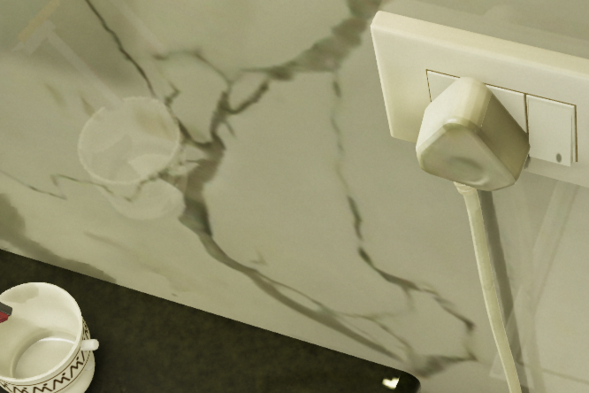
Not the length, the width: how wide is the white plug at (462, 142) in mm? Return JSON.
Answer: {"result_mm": 50}
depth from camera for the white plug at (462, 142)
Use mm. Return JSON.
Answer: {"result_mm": 736}
